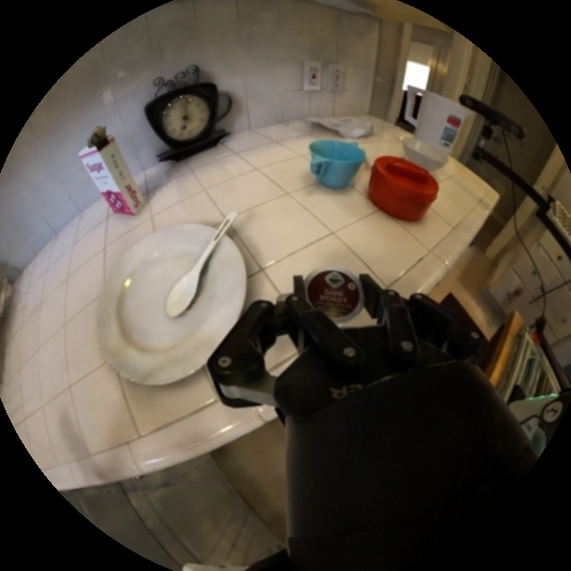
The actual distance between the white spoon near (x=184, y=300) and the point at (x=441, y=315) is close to 23.8 centimeters.
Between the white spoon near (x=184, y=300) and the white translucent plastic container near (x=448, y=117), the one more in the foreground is the white spoon.
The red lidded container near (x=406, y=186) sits 25.4 centimeters from the camera.
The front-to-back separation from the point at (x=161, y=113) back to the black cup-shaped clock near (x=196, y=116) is 5.5 centimeters.
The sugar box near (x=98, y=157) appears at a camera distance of 20.2 centimeters.
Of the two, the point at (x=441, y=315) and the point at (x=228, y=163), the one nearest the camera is the point at (x=441, y=315).
